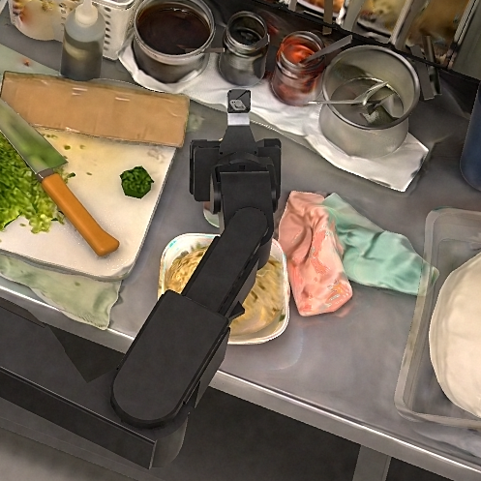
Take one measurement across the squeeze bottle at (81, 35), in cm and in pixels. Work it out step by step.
Actual size ≈ 5.0 cm
Edges: (64, 34), (104, 38)
Apparent size = √((104 − 64)² + (38 − 34)²) = 40 px
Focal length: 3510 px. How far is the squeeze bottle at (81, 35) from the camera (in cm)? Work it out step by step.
Depth = focal length × actual size ÷ apparent size = 3510 × 5.0 ÷ 40 = 438.8 cm
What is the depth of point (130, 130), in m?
4.385
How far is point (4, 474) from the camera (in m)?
5.117
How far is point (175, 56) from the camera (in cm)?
437.8
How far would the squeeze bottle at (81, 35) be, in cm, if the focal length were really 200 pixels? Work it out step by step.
Depth = focal length × actual size ÷ apparent size = 200 × 5.0 ÷ 40 = 25.0 cm
